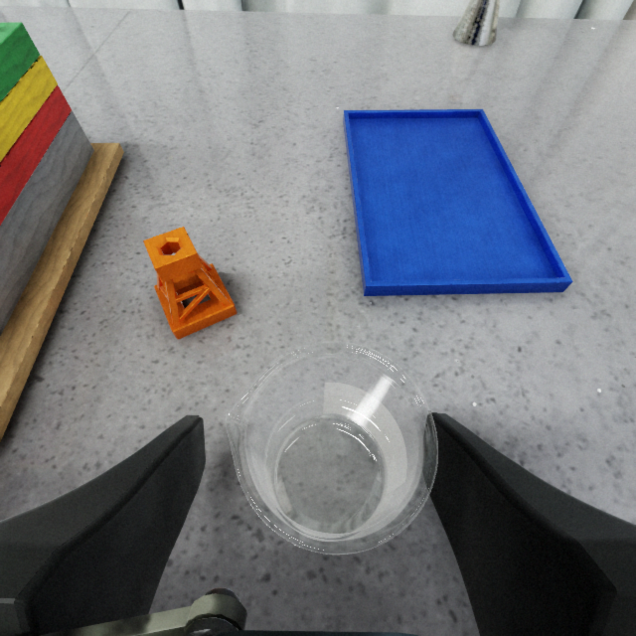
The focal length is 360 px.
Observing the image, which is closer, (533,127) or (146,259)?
(146,259)

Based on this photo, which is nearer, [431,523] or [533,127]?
[431,523]

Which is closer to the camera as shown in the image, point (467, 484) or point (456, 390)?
point (467, 484)

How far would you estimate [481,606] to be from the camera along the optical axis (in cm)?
8.4

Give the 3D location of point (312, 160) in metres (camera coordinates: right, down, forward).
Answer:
(-0.004, -0.107, 0.242)

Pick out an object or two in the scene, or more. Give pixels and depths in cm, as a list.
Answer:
- silver metal jigger (475, 32): 33.2 cm
- clear beaker (349, 426): 11.9 cm
- yellow slab (12, 113): 16.6 cm
- red slab (12, 172): 16.5 cm
- derrick (188, 282): 17.4 cm
- tray (472, 216): 20.7 cm

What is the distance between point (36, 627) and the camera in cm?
5.0

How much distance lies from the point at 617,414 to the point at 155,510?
0.176 meters

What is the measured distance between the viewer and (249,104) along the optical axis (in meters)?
0.280

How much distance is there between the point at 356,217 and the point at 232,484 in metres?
0.148

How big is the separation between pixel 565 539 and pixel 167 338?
6.21 inches

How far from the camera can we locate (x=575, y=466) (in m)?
0.138

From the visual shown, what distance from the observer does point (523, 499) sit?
72 millimetres

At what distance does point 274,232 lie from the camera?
0.205 meters

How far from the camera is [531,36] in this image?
0.352 meters

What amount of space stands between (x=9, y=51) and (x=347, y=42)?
28.4cm

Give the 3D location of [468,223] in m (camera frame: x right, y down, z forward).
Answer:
(0.086, -0.054, 0.203)

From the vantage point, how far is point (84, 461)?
0.138 meters
